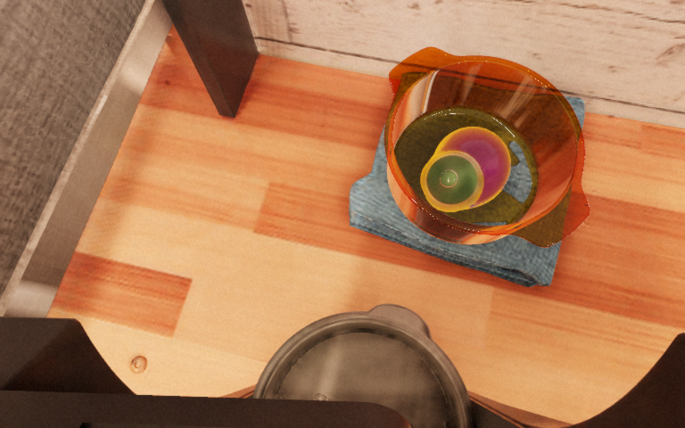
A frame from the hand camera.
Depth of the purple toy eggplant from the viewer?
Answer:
I'd say 16.3cm.
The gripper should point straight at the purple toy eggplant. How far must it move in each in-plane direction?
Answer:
Move the gripper 4.9cm to the right and 6.9cm up.
